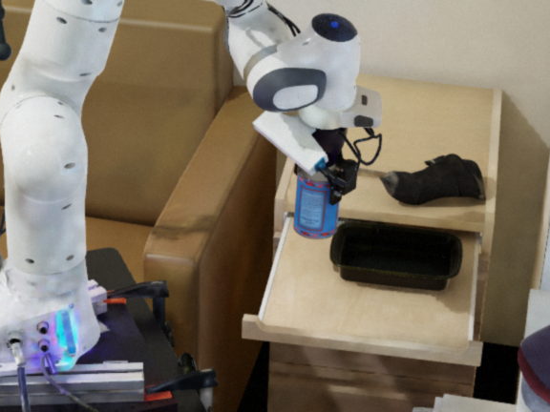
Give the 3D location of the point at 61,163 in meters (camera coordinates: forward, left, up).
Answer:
(1.936, 0.273, 0.054)

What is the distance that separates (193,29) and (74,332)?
1.05 meters

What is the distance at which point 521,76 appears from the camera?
3100 millimetres

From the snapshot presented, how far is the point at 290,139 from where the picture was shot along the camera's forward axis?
2334mm

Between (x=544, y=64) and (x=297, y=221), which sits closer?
(x=297, y=221)

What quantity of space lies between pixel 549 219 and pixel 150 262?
694mm

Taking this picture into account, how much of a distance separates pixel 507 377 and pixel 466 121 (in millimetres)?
750

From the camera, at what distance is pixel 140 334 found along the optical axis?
2.31 metres

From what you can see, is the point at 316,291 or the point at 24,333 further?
the point at 316,291

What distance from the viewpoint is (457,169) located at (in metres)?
2.71

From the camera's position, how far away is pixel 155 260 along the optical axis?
2.62 metres

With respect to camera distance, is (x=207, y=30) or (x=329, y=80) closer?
(x=329, y=80)

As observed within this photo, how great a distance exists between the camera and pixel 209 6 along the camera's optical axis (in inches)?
122.75

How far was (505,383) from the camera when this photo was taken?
137.23 inches

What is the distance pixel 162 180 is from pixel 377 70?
50.4 centimetres

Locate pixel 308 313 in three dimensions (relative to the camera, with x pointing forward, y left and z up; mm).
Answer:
(2482, -56, -176)

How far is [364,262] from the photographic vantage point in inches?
102.73

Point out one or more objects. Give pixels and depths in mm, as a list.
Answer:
- black tray [433, 271]: 2594 mm
- black sock [432, 181]: 2700 mm
